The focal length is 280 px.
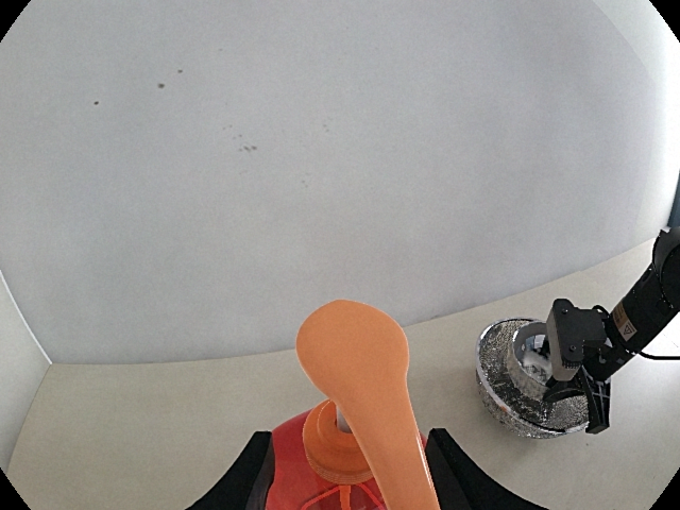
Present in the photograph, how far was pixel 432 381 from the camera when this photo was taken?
1.203ft

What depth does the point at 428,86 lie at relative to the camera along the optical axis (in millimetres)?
302

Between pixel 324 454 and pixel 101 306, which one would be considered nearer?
pixel 324 454

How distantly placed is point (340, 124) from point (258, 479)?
1.074 feet

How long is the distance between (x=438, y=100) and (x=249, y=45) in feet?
0.809

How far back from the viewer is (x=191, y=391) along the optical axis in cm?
33.8

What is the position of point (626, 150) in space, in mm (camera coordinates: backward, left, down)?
(-491, -914, -334)

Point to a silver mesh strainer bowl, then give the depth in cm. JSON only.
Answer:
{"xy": [497, 414], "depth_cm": 25.3}

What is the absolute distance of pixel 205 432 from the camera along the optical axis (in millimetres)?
281

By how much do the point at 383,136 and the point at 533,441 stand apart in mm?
456

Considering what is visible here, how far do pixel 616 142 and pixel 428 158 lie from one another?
715 millimetres

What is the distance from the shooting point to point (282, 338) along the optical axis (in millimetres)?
420

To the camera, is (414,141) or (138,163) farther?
(414,141)

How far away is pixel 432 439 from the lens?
9.1cm

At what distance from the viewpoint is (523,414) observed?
10.97 inches

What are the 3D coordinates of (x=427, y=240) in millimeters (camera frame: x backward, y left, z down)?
(-410, -135, -22)

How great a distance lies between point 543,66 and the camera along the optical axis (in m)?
0.318
